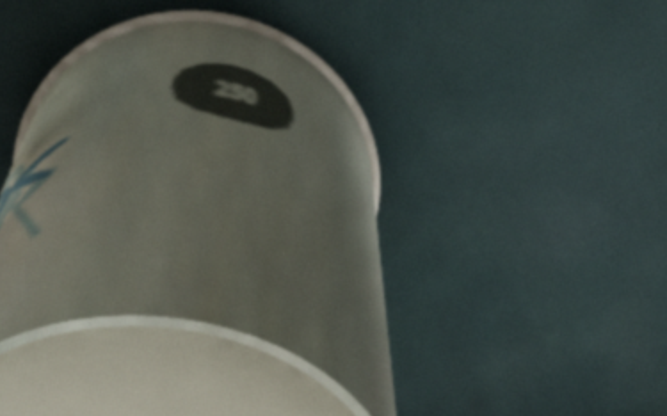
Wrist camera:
The surface at x=639, y=77 — depth in centimeters? Answer: About 14.5 cm
Find the real distance, not the image one, between the surface at x=626, y=11 and the surface at x=502, y=31. Give it in centimeters. Answer: About 2.2 cm
For the surface at x=484, y=331 and the surface at x=626, y=11, whose distance to the camera is larger? Answer: The surface at x=484, y=331
Judge whether the surface at x=386, y=20 lies more than 8 cm away from the camera. Write 1 for yes and 0 for no. Answer: 1
From where this photo was taken, how far away is the surface at x=502, y=31 in centimeters? Answer: About 13.9 cm
Is the gap between the camera and the surface at x=196, y=15 smaller than 30 cm? Write 1 for yes and 0 for no. Answer: 1
